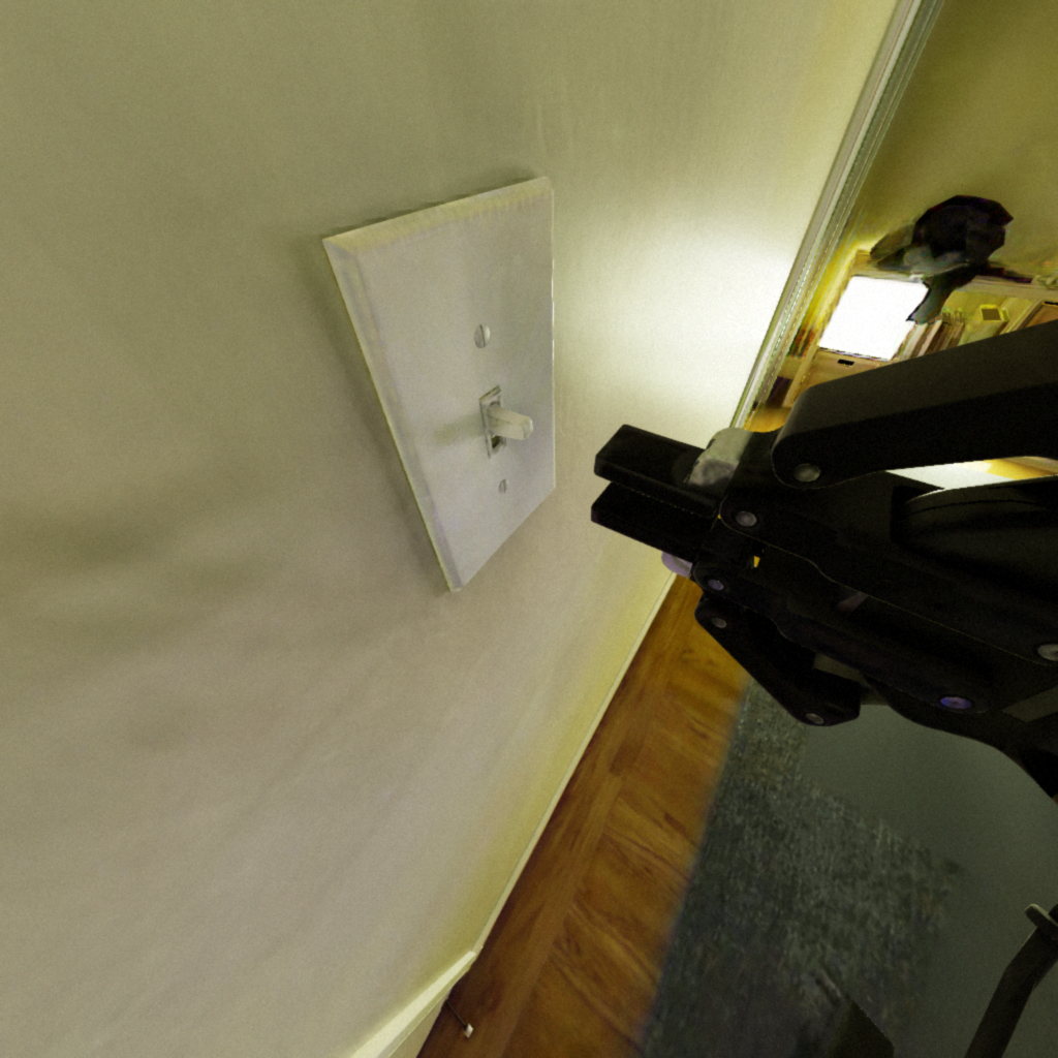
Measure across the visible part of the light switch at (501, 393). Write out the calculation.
Real size ~ 12.0 cm
Edges: (432, 206), (541, 502)
Size in the image = sqrt((541 - 432)**2 + (502 - 206)**2) = 315 px
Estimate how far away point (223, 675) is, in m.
0.094
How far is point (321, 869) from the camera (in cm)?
17.1
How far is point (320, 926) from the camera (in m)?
0.193
